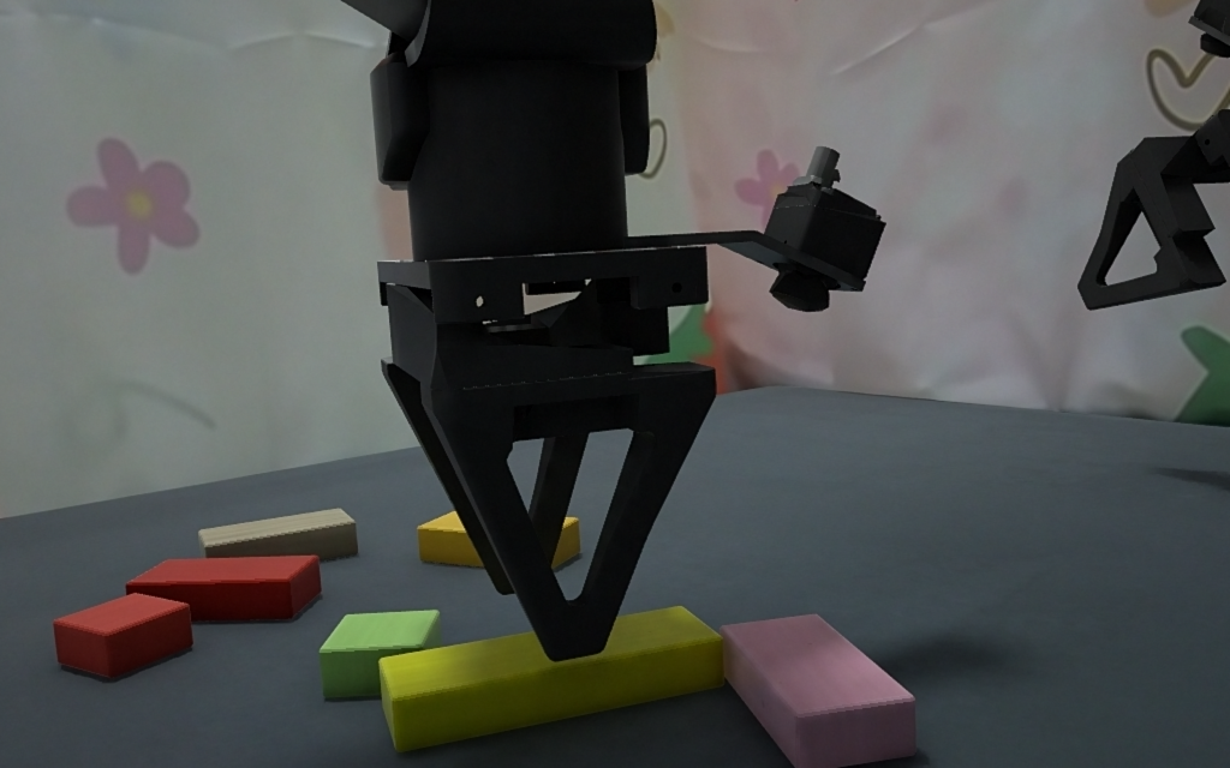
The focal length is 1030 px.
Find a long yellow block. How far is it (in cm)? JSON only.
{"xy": [416, 713], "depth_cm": 26.3}
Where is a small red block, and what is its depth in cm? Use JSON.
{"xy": [101, 636], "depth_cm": 32.0}
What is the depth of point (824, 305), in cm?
29.8
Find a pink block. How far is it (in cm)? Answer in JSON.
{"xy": [852, 697], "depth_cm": 24.5}
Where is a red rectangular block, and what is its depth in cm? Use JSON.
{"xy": [226, 582], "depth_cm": 36.7}
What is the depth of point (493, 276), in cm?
22.0
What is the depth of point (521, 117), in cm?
24.2
